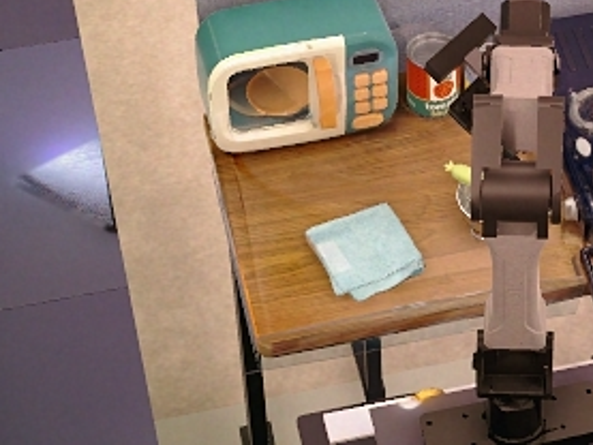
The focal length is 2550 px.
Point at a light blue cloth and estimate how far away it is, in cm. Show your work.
Position in the image: (354, 266)
Opposite edges: (327, 269), (405, 231)
Size in the image = √((405 − 327)² + (269 − 231)²) = 87 px
Physical size ≈ 10.6 cm
Depth = focal length × physical size ÷ size in the image = 2550 × 10.6 ÷ 87 = 310.7 cm
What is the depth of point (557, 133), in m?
2.509
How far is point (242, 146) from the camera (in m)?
3.095
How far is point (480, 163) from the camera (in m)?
2.504
